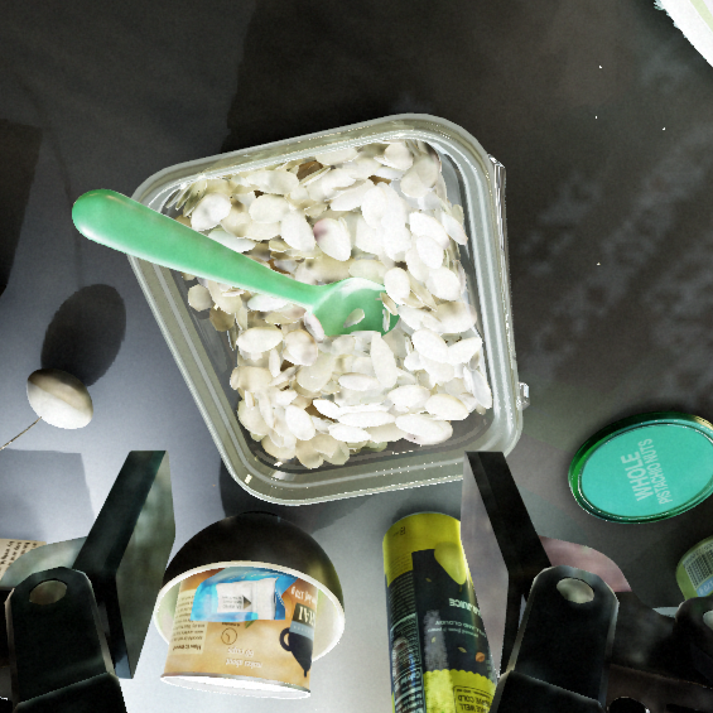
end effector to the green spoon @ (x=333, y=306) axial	17.9 cm
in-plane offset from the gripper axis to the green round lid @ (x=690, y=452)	right: 21.5 cm and down: 13.8 cm
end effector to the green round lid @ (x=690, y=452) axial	23.6 cm
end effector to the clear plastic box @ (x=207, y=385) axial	16.1 cm
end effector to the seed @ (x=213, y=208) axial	15.7 cm
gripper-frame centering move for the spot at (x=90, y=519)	left: 15.6 cm and down: 20.6 cm
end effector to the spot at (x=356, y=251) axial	17.7 cm
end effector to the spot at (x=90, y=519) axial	26.5 cm
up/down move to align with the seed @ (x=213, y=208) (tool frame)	up: 2.4 cm
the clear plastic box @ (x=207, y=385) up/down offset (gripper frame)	down: 5.7 cm
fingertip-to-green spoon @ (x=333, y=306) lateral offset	right: 0.4 cm
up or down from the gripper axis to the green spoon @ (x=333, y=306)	down
